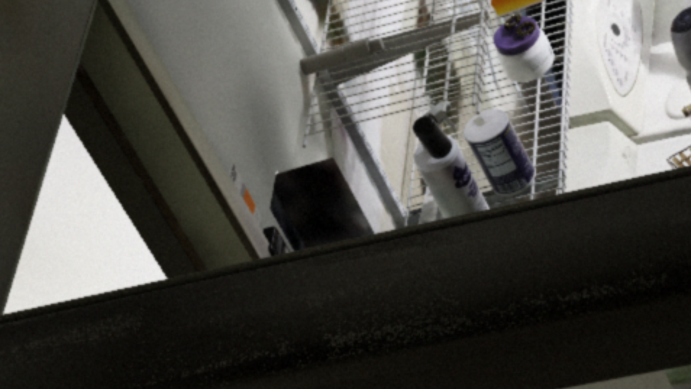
Looking through the camera, the white jar at (528, 67) is about 420 cm away.
Point (606, 65) and the white jar at (528, 67) are 36 cm apart.
Point (170, 88) sits 323 cm from the camera.
Of point (115, 132) and point (273, 28), the lower depth value goes to point (115, 132).
The photo places point (606, 65) at a depth of 451 cm.
